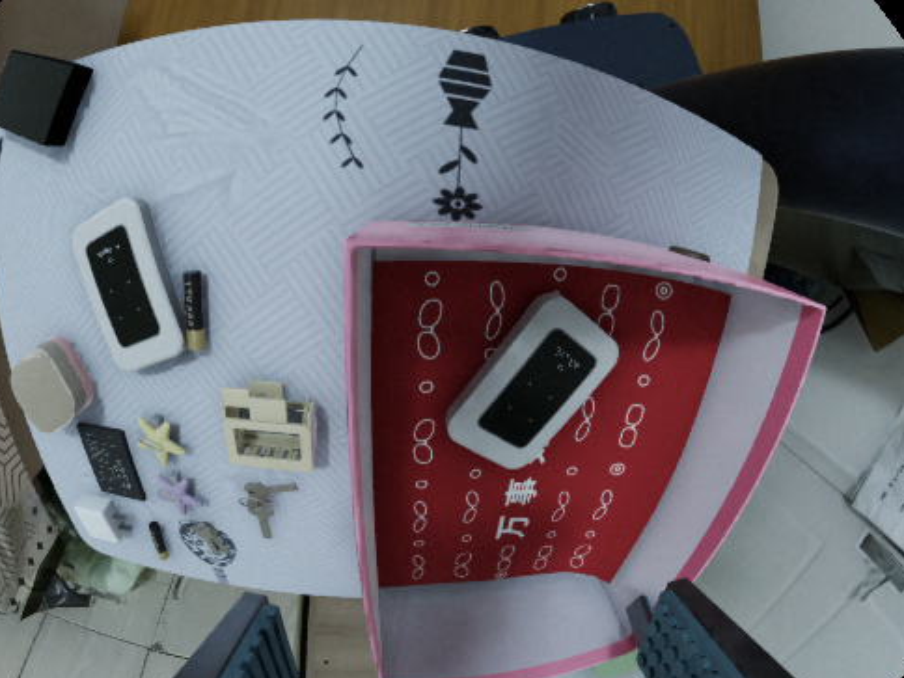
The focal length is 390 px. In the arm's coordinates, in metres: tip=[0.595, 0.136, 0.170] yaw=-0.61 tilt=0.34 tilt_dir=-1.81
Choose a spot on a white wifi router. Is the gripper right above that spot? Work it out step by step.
White wifi router: at (146, 306)
Spot straight below the gripper: (415, 360)
Gap right in the picture ≈ -0.144 m
Gap up in the picture ≈ 0.037 m
Picture right, in the arm's axes = (cos(yaw), sin(yaw)) = (cos(-0.61), sin(-0.61)) = (0.820, -0.573)
Picture up, in the arm's axes = (-sin(yaw), cos(yaw)) = (0.573, 0.820)
Move = gap right · picture right + gap up · picture up = -0.144 · (0.820, -0.573) + 0.037 · (0.573, 0.820) = (-0.097, 0.113) m
New position = tip + move = (0.595, 0.136) + (-0.097, 0.113) = (0.498, 0.249) m
Distance to move = √((-0.097)² + 0.113²) = 0.149 m
Lined up (within 0.02 m)? 0.149 ≥ 0.02, so no
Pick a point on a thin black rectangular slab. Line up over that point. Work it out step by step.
Thin black rectangular slab: at (103, 449)
Spot straight below the gripper: (415, 360)
Gap right in the picture ≈ -0.233 m
Gap up in the picture ≈ -0.065 m
Picture right, in the arm's axes = (cos(yaw), sin(yaw)) = (cos(-0.61), sin(-0.61)) = (0.820, -0.573)
Picture up, in the arm's axes = (-sin(yaw), cos(yaw)) = (0.573, 0.820)
Move = gap right · picture right + gap up · picture up = -0.233 · (0.820, -0.573) + (-0.065) · (0.573, 0.820) = (-0.228, 0.080) m
New position = tip + move = (0.595, 0.136) + (-0.228, 0.080) = (0.367, 0.216) m
Distance to move = √((-0.228)² + 0.080²) = 0.242 m
Lined up to begin with (within 0.02 m)? 0.242 ≥ 0.02, so no
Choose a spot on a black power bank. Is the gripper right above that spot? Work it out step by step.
Black power bank: at (60, 129)
Spot straight below the gripper: (415, 360)
Gap right in the picture ≈ -0.204 m
Gap up in the picture ≈ 0.150 m
Picture right, in the arm's axes = (cos(yaw), sin(yaw)) = (cos(-0.61), sin(-0.61)) = (0.820, -0.573)
Picture up, in the arm's axes = (-sin(yaw), cos(yaw)) = (0.573, 0.820)
Move = gap right · picture right + gap up · picture up = -0.204 · (0.820, -0.573) + 0.150 · (0.573, 0.820) = (-0.081, 0.240) m
New position = tip + move = (0.595, 0.136) + (-0.081, 0.240) = (0.514, 0.376) m
Distance to move = √((-0.081)² + 0.240²) = 0.253 m
Lined up (within 0.02 m)? 0.253 ≥ 0.02, so no
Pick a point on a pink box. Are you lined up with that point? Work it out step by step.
Pink box: at (522, 626)
Spot straight below the gripper: (415, 360)
Gap right in the picture ≈ 0.072 m
Gap up in the picture ≈ -0.217 m
Picture right, in the arm's axes = (cos(yaw), sin(yaw)) = (cos(-0.61), sin(-0.61)) = (0.820, -0.573)
Picture up, in the arm's axes = (-sin(yaw), cos(yaw)) = (0.573, 0.820)
Move = gap right · picture right + gap up · picture up = 0.072 · (0.820, -0.573) + (-0.217) · (0.573, 0.820) = (-0.065, -0.219) m
New position = tip + move = (0.595, 0.136) + (-0.065, -0.219) = (0.530, -0.083) m
Distance to move = √((-0.065)² + (-0.219)²) = 0.228 m
Lined up (within 0.02 m)? 0.228 ≥ 0.02, so no
